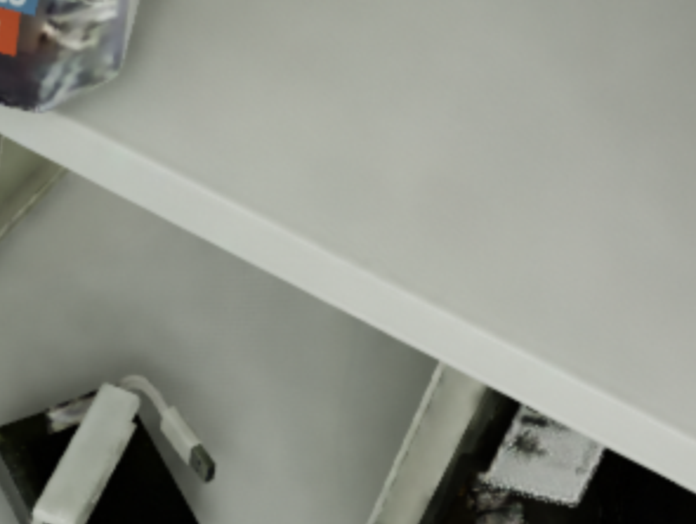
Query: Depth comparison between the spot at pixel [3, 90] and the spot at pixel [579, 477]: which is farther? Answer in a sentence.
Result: The spot at pixel [579, 477] is more distant.
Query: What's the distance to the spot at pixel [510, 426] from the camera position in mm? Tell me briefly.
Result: Close to 679 mm.
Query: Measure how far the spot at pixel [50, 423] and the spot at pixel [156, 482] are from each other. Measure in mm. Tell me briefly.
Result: Best guess: 52 mm.
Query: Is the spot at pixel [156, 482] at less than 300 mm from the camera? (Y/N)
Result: N
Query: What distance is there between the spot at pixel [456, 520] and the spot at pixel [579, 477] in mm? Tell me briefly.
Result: Roughly 50 mm.
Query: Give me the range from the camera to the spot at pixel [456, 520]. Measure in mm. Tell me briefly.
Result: Roughly 667 mm from the viewpoint.
